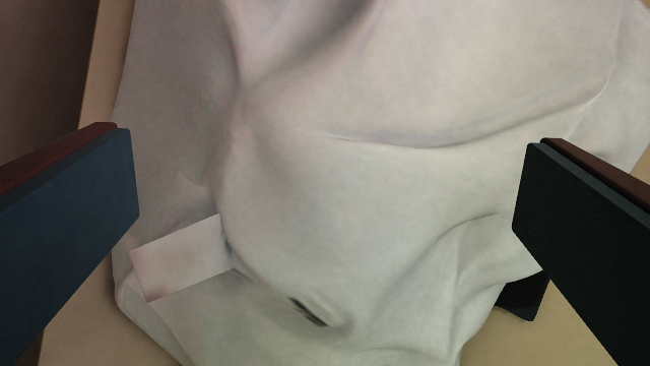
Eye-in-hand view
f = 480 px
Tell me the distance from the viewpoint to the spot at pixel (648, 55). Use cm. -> Maybe 23 cm.
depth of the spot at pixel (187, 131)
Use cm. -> It's about 25 cm away.
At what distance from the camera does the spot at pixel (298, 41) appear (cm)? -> Around 22 cm.
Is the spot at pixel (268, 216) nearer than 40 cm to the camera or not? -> yes
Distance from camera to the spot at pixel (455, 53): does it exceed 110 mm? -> yes
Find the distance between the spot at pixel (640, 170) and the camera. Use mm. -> Somewhere near 313 mm.
